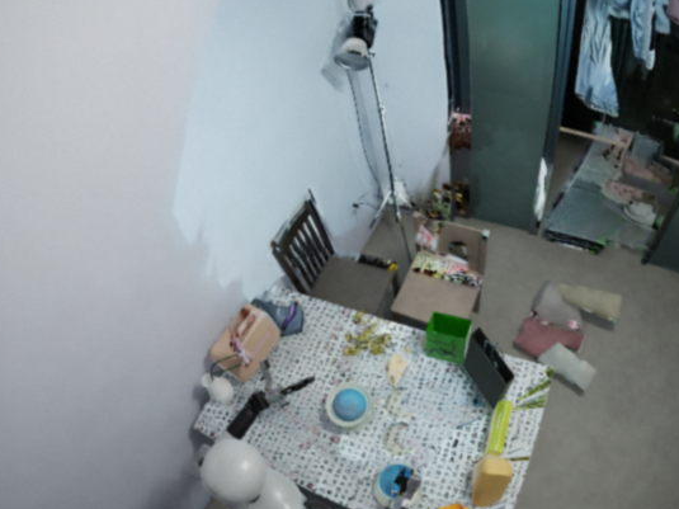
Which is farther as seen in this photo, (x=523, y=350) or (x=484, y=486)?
(x=523, y=350)

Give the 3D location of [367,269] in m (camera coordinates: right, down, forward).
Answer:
(0.171, 0.093, 2.519)

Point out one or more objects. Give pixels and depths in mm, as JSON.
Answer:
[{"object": "black paper bag", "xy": [486, 370], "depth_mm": 1505}, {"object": "green paper bag", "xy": [447, 342], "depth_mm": 1652}, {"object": "white yellow work glove", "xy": [401, 362], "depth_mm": 1841}, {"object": "tan package", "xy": [489, 470], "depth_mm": 1258}, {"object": "cream plate", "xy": [348, 423], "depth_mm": 1651}]

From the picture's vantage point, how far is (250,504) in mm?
1124

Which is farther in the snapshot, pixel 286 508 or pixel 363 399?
pixel 363 399

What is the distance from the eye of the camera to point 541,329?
2.430 metres

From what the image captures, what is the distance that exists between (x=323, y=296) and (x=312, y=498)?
46.50 inches

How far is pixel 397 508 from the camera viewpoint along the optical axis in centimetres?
124.9

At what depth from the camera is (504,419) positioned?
1413 mm

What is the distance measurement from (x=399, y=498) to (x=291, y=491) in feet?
1.331

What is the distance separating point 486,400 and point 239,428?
1.073 meters

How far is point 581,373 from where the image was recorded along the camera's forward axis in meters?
2.112

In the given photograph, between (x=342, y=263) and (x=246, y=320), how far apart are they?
884 mm

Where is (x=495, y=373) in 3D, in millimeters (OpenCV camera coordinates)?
(586, 445, 1427)

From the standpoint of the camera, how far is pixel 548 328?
8.015 ft

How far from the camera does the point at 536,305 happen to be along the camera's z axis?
246.4 centimetres

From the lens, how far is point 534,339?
7.839ft

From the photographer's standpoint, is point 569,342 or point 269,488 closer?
point 269,488
